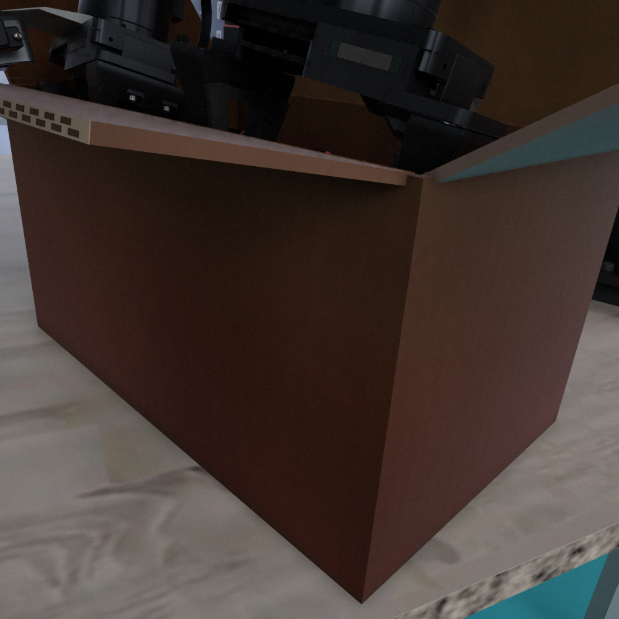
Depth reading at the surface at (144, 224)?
Roughly 30.2 centimeters.

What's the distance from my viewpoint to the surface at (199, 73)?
Depth: 24.2 centimeters.

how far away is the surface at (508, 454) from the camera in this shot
It's about 33.6 centimeters away.

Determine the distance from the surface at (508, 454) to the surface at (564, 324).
About 8.4 centimeters apart.

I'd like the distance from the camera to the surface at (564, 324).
33.0 centimeters from the camera.

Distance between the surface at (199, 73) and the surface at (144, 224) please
I get 9.2 centimeters.

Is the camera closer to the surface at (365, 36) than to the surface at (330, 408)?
yes

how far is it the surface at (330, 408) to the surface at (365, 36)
Just about 14.1 centimeters.

